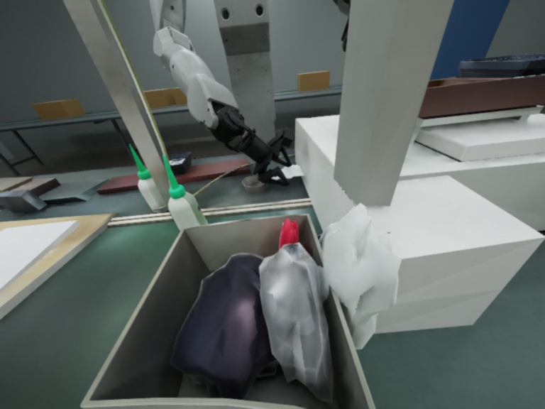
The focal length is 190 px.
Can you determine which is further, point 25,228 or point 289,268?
point 25,228

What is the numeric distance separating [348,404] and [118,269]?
1.386ft

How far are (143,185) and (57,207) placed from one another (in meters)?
0.380

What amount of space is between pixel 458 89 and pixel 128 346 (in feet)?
1.632

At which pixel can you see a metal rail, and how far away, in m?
(282,204), 0.491 m

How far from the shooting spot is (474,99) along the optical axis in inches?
11.17

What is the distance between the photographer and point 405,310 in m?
0.213

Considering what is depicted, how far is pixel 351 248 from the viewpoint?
15.8 centimetres

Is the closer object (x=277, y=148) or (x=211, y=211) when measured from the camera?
(x=211, y=211)

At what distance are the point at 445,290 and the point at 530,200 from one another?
10.14 inches

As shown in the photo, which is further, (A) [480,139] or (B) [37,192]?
(B) [37,192]

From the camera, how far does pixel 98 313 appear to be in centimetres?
30.2

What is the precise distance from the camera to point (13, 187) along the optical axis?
61.9cm

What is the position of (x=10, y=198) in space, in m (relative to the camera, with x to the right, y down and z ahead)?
(-0.742, -0.017, 0.541)

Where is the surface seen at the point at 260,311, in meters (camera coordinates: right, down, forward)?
(-0.013, 0.111, 0.197)

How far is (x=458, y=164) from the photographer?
0.263 m

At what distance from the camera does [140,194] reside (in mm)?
618

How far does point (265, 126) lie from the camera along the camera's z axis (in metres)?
0.942
